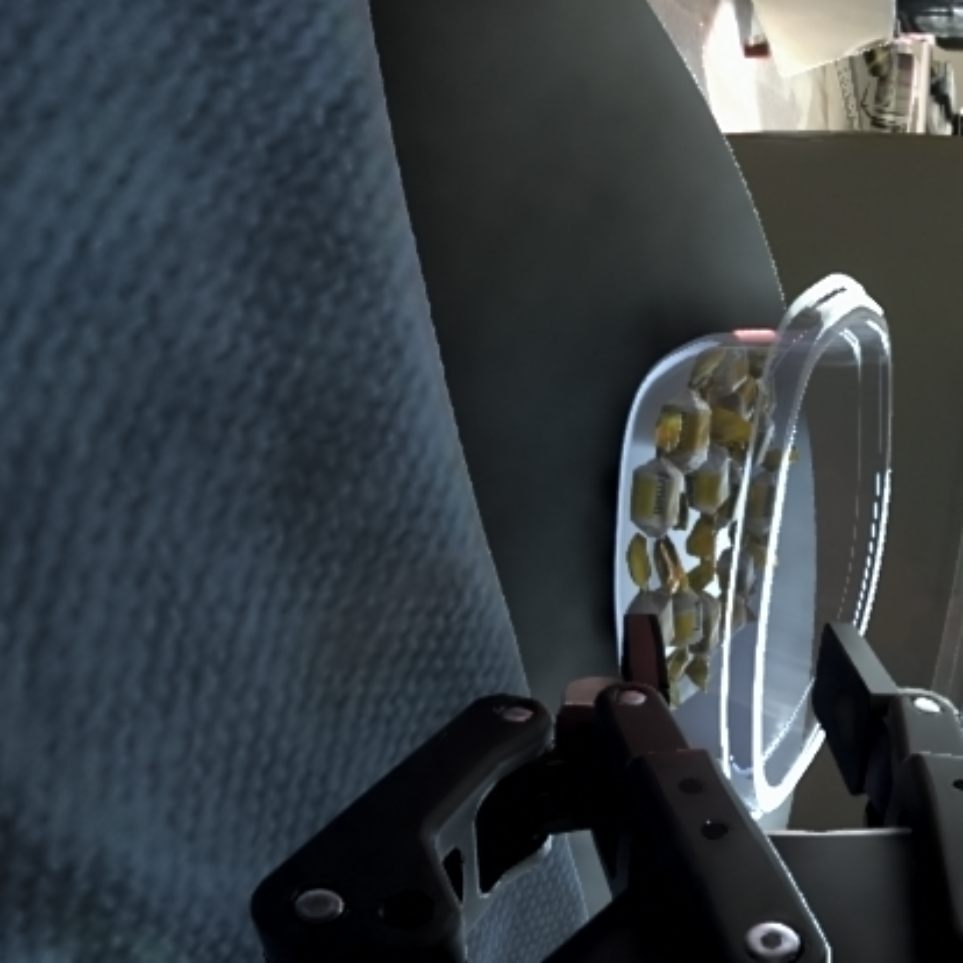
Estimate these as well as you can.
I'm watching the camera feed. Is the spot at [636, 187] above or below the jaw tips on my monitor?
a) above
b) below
a) above

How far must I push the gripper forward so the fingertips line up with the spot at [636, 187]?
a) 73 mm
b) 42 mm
a) 73 mm

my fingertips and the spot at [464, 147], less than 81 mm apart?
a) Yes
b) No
b) No

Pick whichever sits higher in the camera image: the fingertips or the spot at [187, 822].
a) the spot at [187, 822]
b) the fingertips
b) the fingertips

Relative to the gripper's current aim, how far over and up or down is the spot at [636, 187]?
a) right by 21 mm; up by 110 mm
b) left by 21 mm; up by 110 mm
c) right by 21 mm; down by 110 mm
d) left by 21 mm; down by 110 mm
b) left by 21 mm; up by 110 mm

